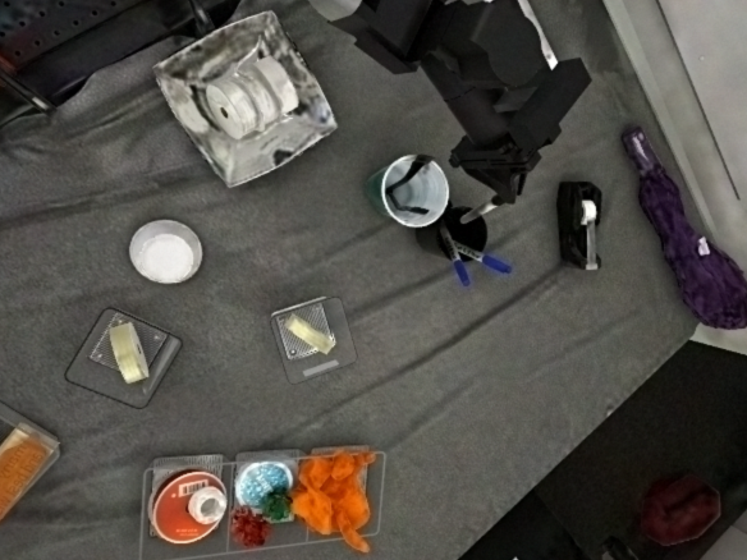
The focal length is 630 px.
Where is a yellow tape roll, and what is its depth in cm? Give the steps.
Location: (131, 348)
Edge pixels: (119, 326), (138, 380)
Apparent span = sqrt((138 - 119)^2 + (380 - 326)^2) = 57 px
Physical span ≈ 7.3 cm
Depth = focal length * physical span / apparent span = 630 * 7.3 / 57 = 80.7 cm
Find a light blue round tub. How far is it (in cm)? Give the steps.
Location: (255, 478)
Edge pixels: (234, 489), (292, 484)
Apparent span = sqrt((292 - 234)^2 + (489 - 484)^2) = 58 px
Physical span ≈ 8.1 cm
Depth = focal length * physical span / apparent span = 630 * 8.1 / 58 = 88.0 cm
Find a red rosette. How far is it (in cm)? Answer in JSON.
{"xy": [251, 529], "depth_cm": 89.0}
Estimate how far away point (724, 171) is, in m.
1.14
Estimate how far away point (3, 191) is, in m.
0.79
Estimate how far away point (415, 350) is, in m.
1.03
